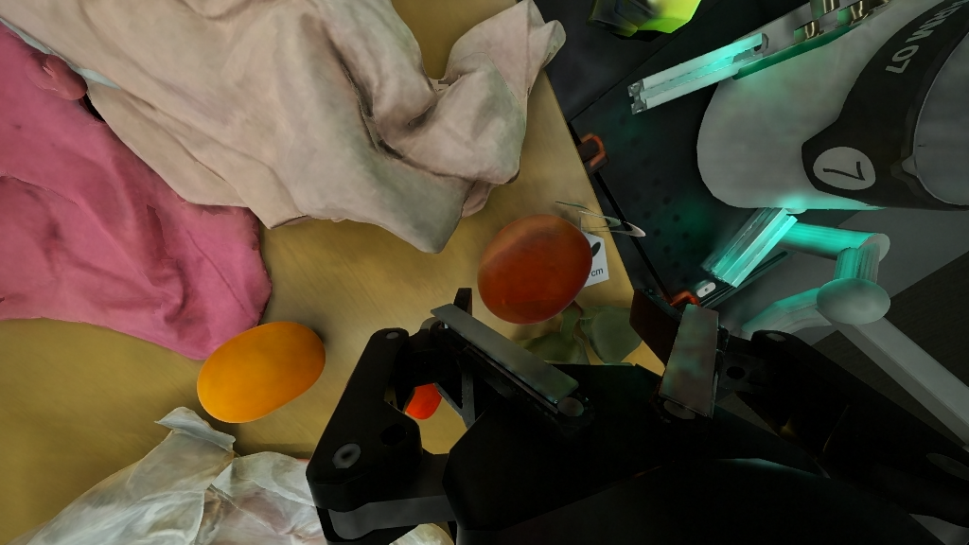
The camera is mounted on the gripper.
Lateral offset, tool tip to the orange fruit at (284, 358)?
Answer: Left by 171 millimeters
Could you tell me the side and height adjustment to line the gripper up with pixel (454, 185)?
Answer: Left by 53 millimeters and up by 59 millimeters
Pixel (177, 136) within 100 millimeters of the fingers' ends? (yes/no)
Answer: No
Figure out the distance from the fingertips to pixel (772, 257).
Answer: Around 349 millimeters
Question for the scene: gripper goes 30 millimeters ahead in its facing direction — is pixel (454, 185) still beyond it? (yes/no)
Answer: No
How deep is the orange fruit at (284, 358) relative to the fingertips, in the gripper's pointing direction?
Answer: Around 6 millimeters
